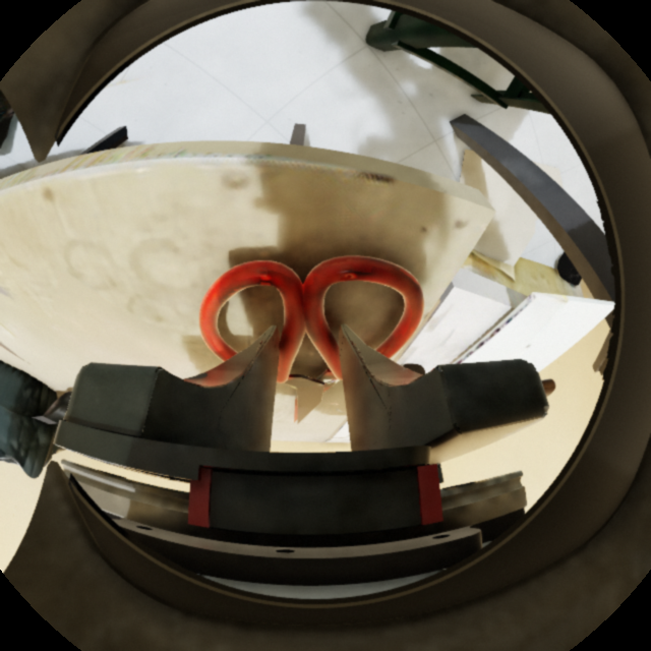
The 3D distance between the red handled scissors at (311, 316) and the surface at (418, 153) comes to 733 mm.
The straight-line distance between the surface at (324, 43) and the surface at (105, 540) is 739 mm.
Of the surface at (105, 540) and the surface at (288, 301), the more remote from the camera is the surface at (288, 301).
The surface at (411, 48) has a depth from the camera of 310 mm.
